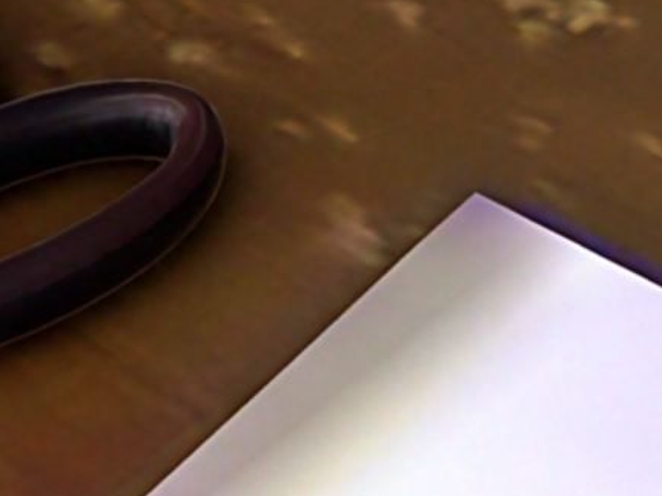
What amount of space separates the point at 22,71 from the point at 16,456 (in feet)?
0.310

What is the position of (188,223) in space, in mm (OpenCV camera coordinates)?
(-24, -4, 496)

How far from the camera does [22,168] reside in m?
0.505

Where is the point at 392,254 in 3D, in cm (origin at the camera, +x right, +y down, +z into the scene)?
(1.0, 0.1, 50.2)

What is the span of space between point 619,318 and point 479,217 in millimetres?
32

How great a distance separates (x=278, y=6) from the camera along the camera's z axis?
0.550 m

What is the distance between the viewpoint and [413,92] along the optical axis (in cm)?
53.3

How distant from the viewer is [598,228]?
508 mm

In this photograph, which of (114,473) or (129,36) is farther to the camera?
(129,36)

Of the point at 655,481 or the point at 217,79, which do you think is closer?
the point at 655,481

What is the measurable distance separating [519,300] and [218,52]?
85 millimetres

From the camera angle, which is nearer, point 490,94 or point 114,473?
point 114,473

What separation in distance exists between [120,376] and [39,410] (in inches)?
0.58

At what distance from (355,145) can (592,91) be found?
0.045 m

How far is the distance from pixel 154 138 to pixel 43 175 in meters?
0.021

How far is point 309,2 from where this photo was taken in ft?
1.809

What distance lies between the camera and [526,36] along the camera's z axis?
1.790ft

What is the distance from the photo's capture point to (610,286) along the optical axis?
0.490 meters

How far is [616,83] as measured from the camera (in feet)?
1.760

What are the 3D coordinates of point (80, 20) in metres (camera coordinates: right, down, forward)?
(-0.046, -0.042, 0.546)

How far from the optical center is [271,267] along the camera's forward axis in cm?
49.9
